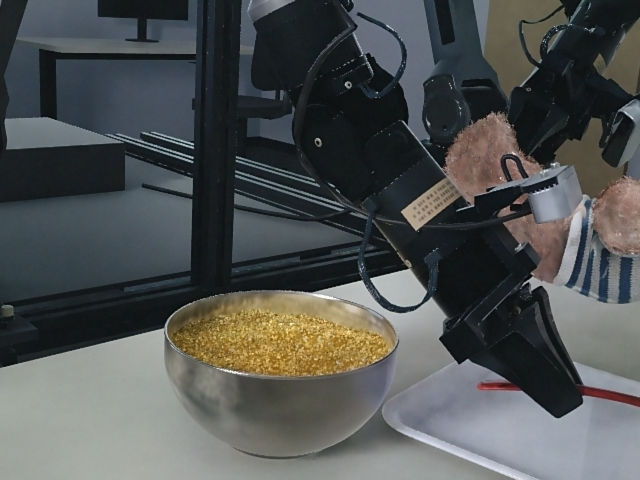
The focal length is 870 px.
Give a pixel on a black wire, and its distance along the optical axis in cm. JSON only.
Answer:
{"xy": [239, 206], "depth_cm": 116.8}

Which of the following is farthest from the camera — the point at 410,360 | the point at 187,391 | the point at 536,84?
the point at 536,84

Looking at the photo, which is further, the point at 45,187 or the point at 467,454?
the point at 45,187

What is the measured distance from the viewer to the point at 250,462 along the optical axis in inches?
20.95

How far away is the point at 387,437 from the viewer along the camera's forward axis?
573 millimetres

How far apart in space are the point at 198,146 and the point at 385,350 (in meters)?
0.355

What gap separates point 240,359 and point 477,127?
0.307m

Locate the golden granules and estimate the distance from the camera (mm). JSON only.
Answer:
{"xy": [292, 341], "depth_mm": 566}

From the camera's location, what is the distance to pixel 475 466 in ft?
1.784

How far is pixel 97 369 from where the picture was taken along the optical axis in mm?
648

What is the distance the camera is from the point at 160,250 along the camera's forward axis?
3.174 feet

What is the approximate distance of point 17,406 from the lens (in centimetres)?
58.4

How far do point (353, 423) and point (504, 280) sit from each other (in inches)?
5.00

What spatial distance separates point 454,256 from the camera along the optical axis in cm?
54.2

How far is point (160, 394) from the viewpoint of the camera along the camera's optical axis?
2.015ft

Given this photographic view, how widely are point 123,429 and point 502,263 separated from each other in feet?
0.870

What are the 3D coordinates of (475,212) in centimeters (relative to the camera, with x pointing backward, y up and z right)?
(-53.6, 1.7, 9.6)

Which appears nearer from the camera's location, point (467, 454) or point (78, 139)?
point (467, 454)

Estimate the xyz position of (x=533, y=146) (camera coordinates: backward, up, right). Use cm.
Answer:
(-76.0, 8.2, 18.7)
